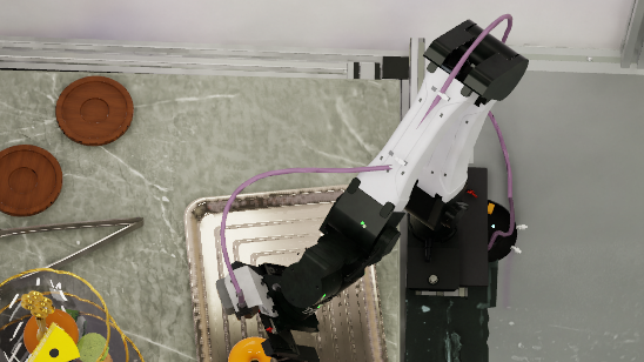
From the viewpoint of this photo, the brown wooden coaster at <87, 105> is 3.33 m away.
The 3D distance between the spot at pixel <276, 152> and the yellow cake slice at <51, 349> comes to 0.56 m.
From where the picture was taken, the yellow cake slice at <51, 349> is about 2.88 m away.
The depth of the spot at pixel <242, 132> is 3.32 m.
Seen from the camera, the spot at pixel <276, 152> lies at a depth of 3.30 m.
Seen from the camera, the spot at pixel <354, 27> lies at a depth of 3.38 m.
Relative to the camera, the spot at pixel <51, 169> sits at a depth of 3.28 m.
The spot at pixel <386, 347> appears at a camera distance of 3.16 m.
